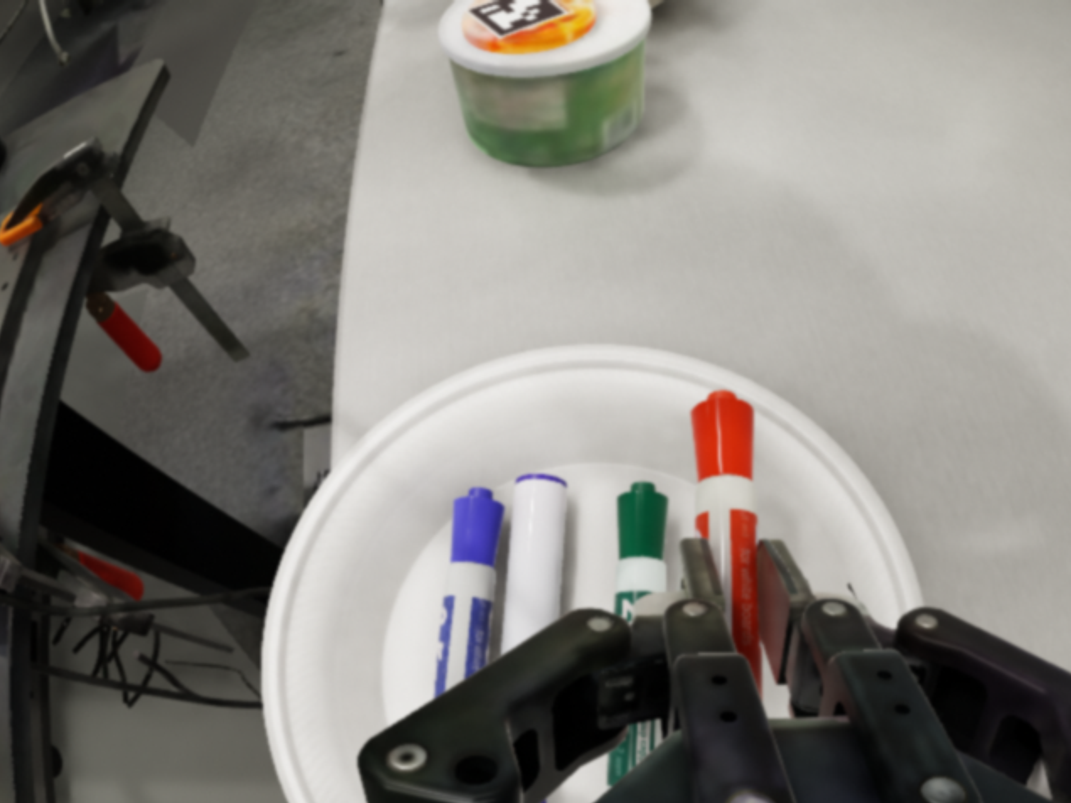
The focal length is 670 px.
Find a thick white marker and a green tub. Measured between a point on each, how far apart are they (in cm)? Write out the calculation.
Thick white marker: at (540, 589), depth ≈ 21.7 cm
Green tub: at (584, 97), depth ≈ 27.3 cm
Gap across the image ≈ 21.3 cm
Depth gap = 27.3 - 21.7 = 5.6 cm
Distance = √(gap across the image² + depth gap²) = √(21.3² + 5.6²) = 22.0 cm
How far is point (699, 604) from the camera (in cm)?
12.7
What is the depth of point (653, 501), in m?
0.228
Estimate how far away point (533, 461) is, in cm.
24.9
